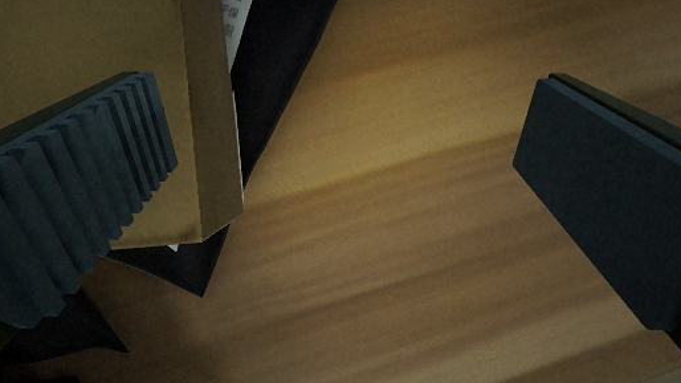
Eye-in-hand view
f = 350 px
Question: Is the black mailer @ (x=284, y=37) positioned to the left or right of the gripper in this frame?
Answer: The answer is left.

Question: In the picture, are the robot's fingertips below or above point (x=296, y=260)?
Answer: In the picture, the robot's fingertips are above point (x=296, y=260).

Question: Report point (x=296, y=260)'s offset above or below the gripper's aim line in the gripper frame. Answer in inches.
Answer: The gripper should go 5.9 in down.

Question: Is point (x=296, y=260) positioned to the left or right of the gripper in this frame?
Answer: The answer is left.

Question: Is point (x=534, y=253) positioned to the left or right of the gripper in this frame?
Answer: The answer is right.

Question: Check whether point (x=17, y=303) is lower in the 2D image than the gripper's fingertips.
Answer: Yes.

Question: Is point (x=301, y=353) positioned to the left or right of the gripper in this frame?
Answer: The answer is left.

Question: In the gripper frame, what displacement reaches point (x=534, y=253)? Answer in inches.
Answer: The gripper should go 5.8 in right, 6.3 in down and 4.6 in forward.

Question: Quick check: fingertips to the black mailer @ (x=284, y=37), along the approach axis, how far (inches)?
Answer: Roughly 5.3 in.

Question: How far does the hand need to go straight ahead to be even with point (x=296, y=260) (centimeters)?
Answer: Close to 9.9 cm.

